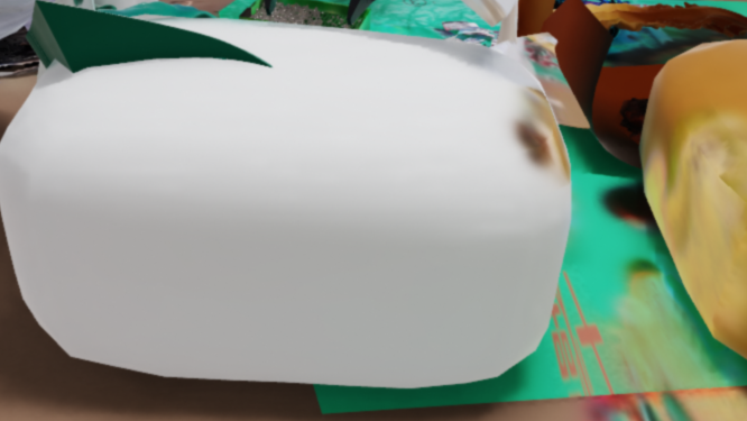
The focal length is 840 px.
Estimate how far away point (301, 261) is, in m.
0.46
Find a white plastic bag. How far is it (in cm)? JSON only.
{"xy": [430, 157], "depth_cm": 44.9}
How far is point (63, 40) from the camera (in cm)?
46.7
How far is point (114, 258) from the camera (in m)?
0.46
